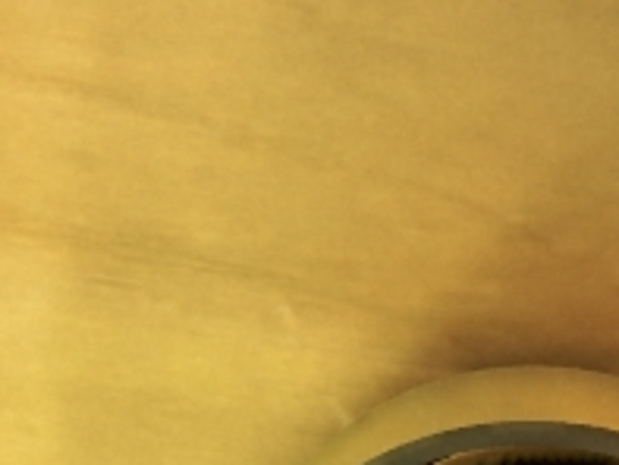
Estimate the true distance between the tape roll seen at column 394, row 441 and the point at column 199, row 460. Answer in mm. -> 37
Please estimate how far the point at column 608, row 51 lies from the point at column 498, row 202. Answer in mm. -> 24
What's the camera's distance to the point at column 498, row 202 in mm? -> 254
